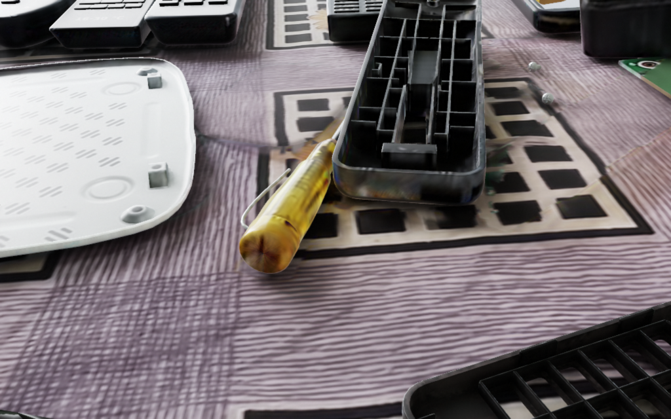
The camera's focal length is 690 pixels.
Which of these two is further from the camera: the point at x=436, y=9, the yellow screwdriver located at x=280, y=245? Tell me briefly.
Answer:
That would be the point at x=436, y=9.
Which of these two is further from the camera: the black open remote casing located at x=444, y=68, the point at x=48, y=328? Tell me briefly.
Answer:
That would be the black open remote casing located at x=444, y=68.
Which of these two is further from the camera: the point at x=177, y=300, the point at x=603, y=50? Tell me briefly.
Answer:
That would be the point at x=603, y=50.
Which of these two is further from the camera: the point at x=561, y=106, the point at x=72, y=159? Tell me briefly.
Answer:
That would be the point at x=561, y=106.
